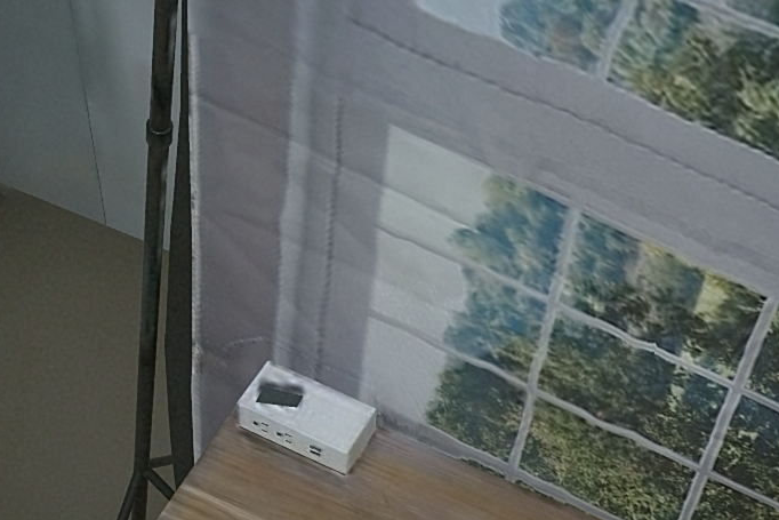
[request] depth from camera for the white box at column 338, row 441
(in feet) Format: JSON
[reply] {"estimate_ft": 6}
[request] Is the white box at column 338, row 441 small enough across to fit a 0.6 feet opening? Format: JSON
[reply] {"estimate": true}
